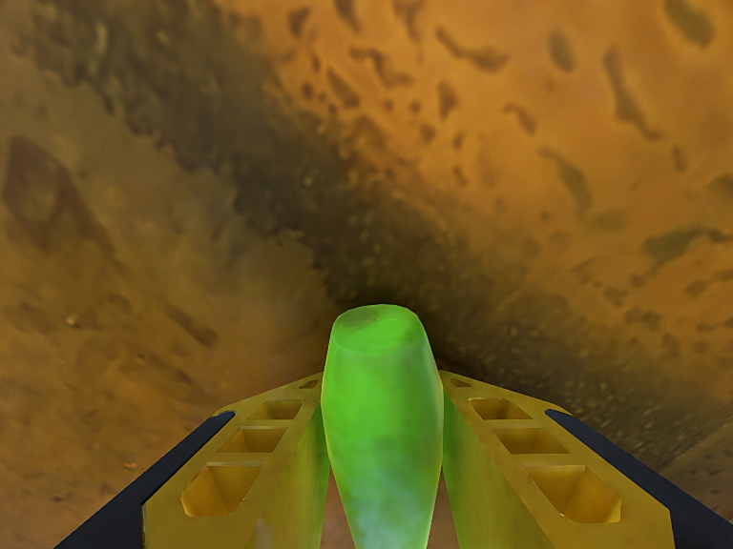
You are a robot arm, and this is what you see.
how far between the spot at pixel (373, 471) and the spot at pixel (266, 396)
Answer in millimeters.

Somewhere around 35 mm.

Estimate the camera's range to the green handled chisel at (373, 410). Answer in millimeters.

Depth: 55 mm.

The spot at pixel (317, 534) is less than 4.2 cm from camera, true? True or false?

False

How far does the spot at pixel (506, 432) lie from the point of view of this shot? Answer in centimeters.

Somewhere near 5.5 cm.

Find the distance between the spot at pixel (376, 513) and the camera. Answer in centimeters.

It's about 6.4 cm away.

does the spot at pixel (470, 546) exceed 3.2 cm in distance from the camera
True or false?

True

